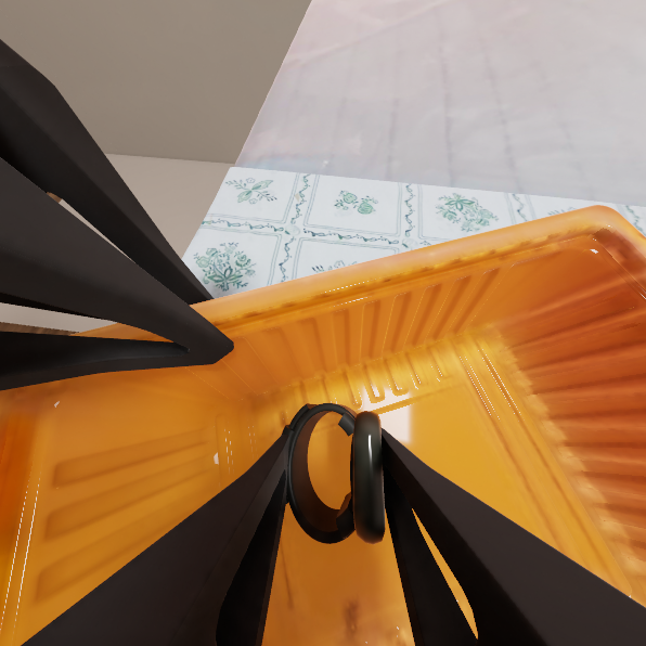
depth margin point x=402, y=373 over the black smartwatch located at x=366, y=430: 5.3cm.
nearest pick (point x=321, y=343, point x=483, y=362): Point x=321, y=343.
direct distance the black smartwatch located at x=366, y=430–point x=206, y=494: 9.7cm.
point x=206, y=494 camera depth: 10.5cm.
